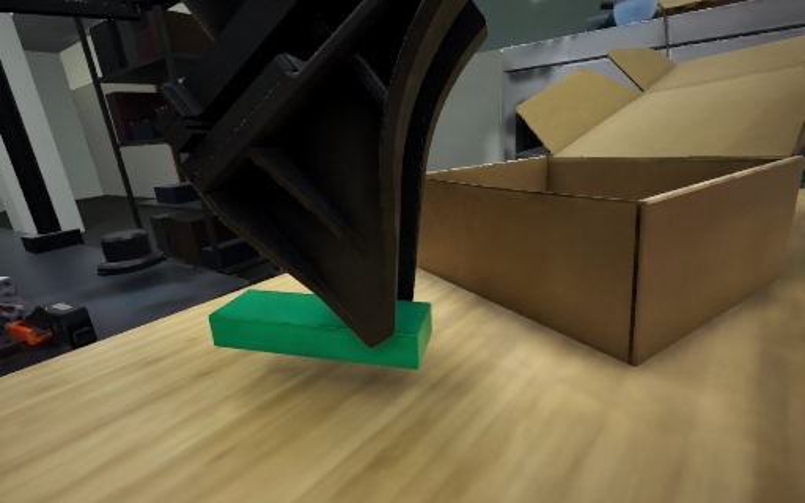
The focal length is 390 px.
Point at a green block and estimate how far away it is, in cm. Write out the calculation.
Pixel: (308, 316)
Edge pixels: (209, 319), (430, 336)
Size in pixels = √((430 - 209)² + (336 - 319)²) = 222 px
True size ≈ 9.2 cm
Distance = focal length × true size / size in pixels = 390 × 9.2 / 222 = 16.2 cm
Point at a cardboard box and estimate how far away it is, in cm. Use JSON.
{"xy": [681, 190], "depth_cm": 15.2}
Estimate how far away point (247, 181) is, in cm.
13.2
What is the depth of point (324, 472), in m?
0.126
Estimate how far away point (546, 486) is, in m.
0.113
